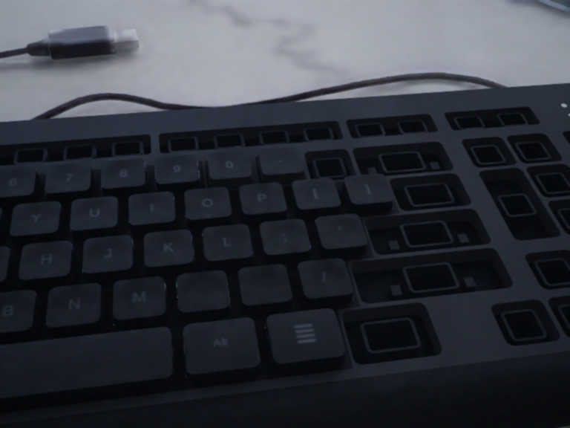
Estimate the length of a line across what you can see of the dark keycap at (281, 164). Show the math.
Real span ≈ 1.6 cm
Edge pixels: (258, 167), (301, 163)
Span in pixels = √((301 − 258)² + (167 − 163)²) = 43 px
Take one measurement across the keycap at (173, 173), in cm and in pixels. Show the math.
Real span ≈ 1.6 cm
Edge pixels: (155, 175), (198, 172)
Span in pixels = √((198 − 155)² + (175 − 172)²) = 43 px
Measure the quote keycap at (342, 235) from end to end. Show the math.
Real span ≈ 1.7 cm
Edge pixels: (315, 238), (364, 233)
Span in pixels = √((364 − 315)² + (238 − 233)²) = 49 px
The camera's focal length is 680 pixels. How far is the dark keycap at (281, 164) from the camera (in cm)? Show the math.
Depth = focal length × real span ÷ span in pixels = 680 × 1.6 ÷ 43 = 25.3 cm
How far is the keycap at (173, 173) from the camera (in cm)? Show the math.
Depth = focal length × real span ÷ span in pixels = 680 × 1.6 ÷ 43 = 25.3 cm
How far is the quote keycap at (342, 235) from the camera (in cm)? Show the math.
Depth = focal length × real span ÷ span in pixels = 680 × 1.7 ÷ 49 = 23.6 cm
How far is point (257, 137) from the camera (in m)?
0.28
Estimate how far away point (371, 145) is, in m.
0.27
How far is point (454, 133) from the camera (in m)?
0.28
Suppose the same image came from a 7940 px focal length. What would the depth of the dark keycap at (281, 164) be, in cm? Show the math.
Depth = focal length × real span ÷ span in pixels = 7940 × 1.6 ÷ 43 = 295.4 cm
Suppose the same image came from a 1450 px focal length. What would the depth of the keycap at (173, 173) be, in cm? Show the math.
Depth = focal length × real span ÷ span in pixels = 1450 × 1.6 ÷ 43 = 54.0 cm
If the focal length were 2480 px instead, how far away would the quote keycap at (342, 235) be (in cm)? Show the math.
Depth = focal length × real span ÷ span in pixels = 2480 × 1.7 ÷ 49 = 86.0 cm
